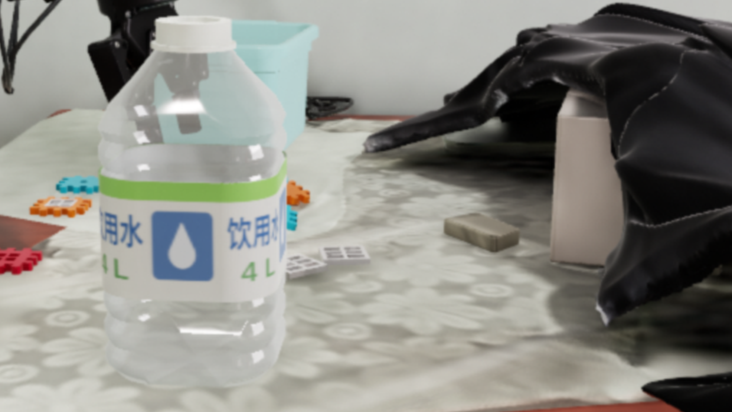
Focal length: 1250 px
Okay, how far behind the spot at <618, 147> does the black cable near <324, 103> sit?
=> approximately 695 mm
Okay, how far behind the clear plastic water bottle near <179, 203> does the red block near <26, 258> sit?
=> approximately 255 mm
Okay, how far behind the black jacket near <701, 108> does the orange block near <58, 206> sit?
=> approximately 241 mm
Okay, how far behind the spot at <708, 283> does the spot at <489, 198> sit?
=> approximately 243 mm
